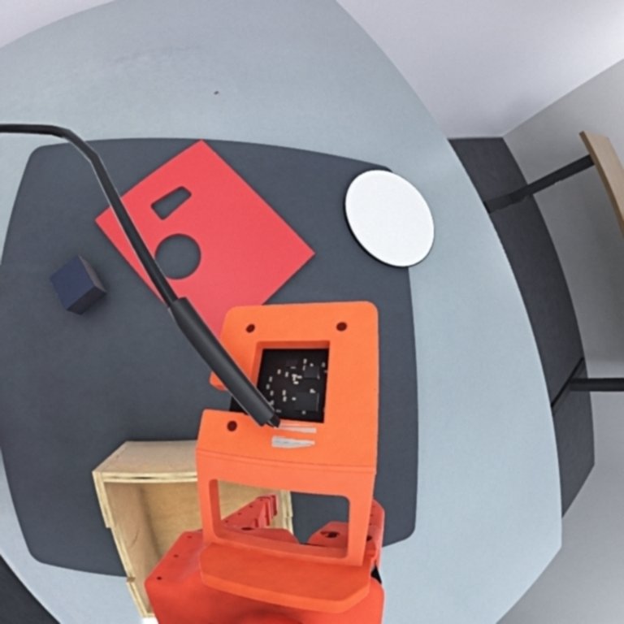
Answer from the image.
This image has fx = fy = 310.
Seen from the camera, pixel (x=447, y=115) lies at a depth of 1159 millimetres.
The distance separating pixel (x=139, y=300) and the dark cube at (x=78, y=286) is roughly 51 millimetres.
Looking through the camera, the dark cube at (x=78, y=286) is about 174 millimetres away.
The z-distance from the camera to pixel (x=522, y=30) is 553 millimetres.
In camera coordinates, pixel (x=139, y=300) has a depth of 215 millimetres.
